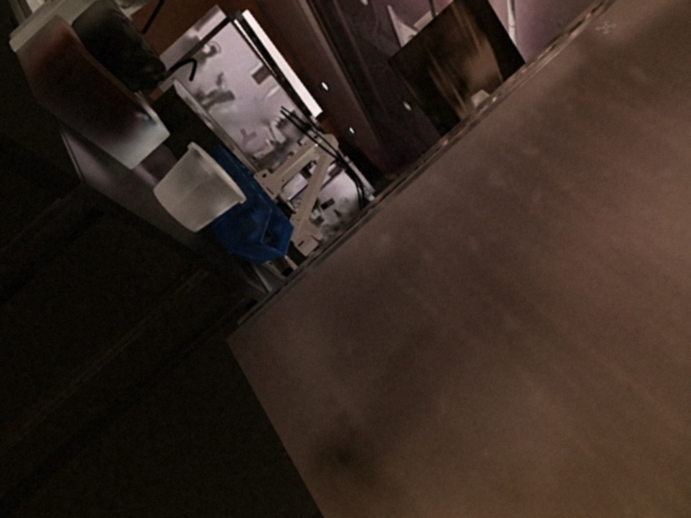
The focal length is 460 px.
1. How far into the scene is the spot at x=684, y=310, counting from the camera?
about 59 cm
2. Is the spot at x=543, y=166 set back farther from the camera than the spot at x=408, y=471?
yes
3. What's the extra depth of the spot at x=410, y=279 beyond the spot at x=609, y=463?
about 20 cm
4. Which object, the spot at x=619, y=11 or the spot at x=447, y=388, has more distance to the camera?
the spot at x=619, y=11
